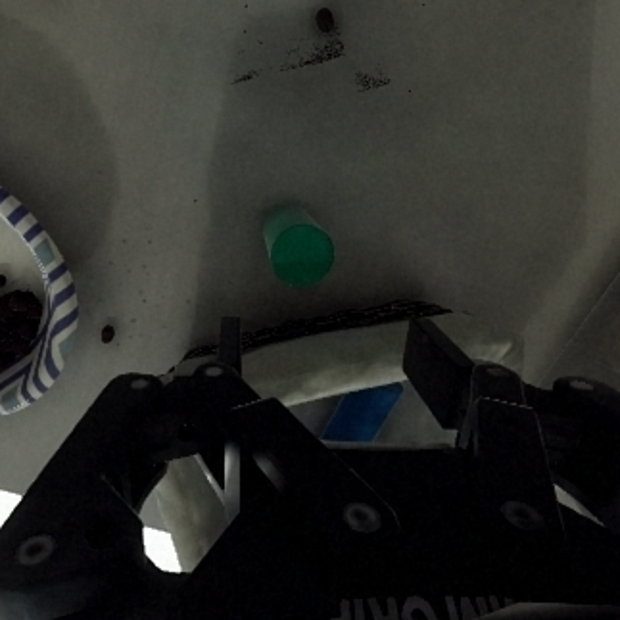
### Now determine: pixel (365, 384) or pixel (394, 540), which is farther from the camera?
Pixel (365, 384)

### How far off is the green cylinder at (306, 240) from whoever took this picture?
Approximately 20.3 cm

### Can you measure pixel (48, 350) to the green cylinder at (306, 240)?
Approximately 14.9 cm

### From where this photo was taken, how far away is pixel (48, 350)?
Approximately 22.5 cm

